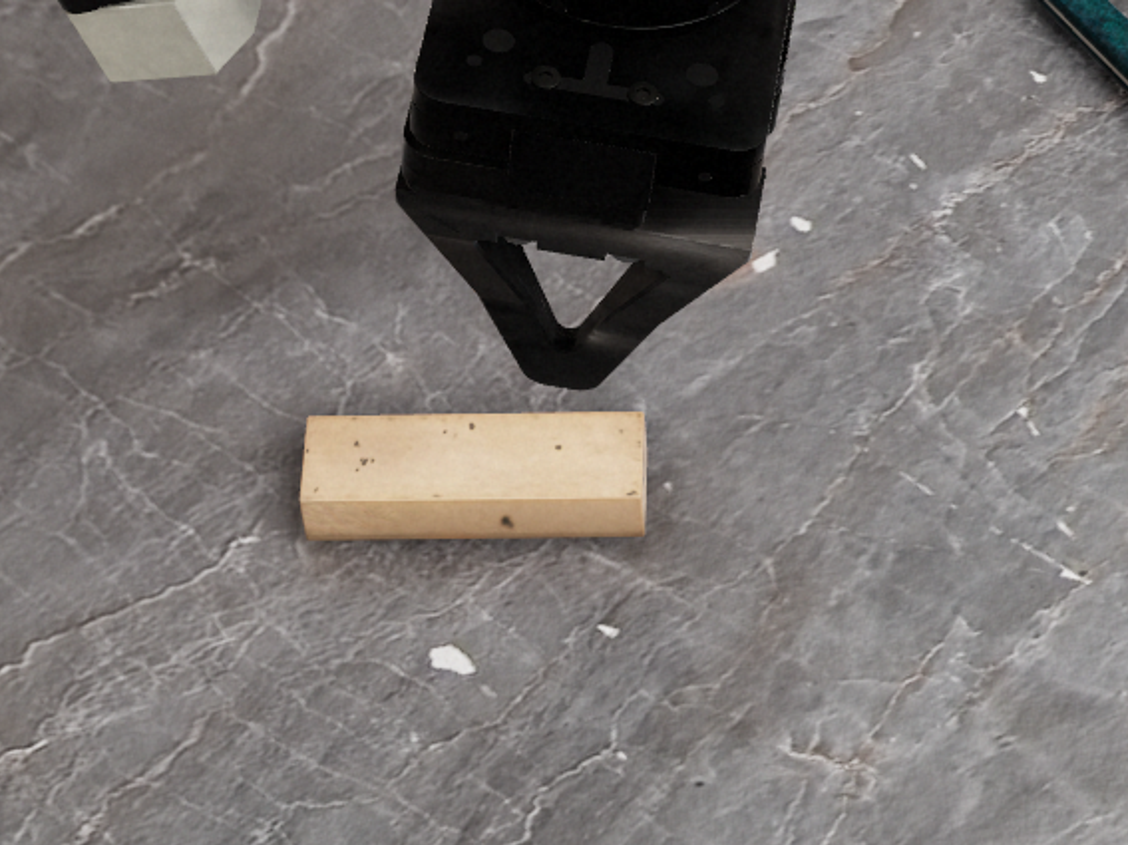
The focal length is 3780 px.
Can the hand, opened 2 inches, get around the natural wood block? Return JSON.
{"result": true}
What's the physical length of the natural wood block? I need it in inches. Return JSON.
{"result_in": 3.0}
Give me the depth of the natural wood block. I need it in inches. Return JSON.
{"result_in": 32.3}
